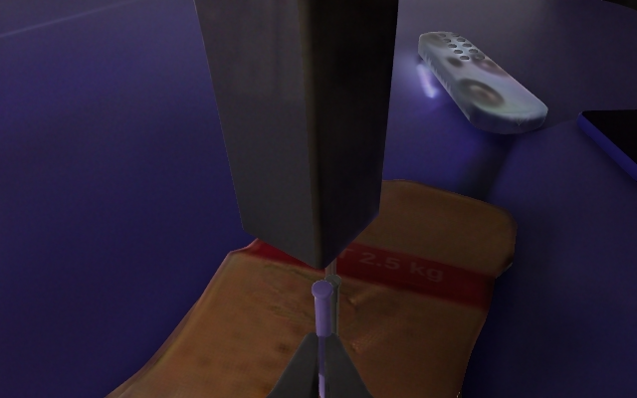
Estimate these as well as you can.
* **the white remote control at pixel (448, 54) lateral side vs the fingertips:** right
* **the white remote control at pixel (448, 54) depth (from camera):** 39.1 cm
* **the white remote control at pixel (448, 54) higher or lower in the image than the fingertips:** higher
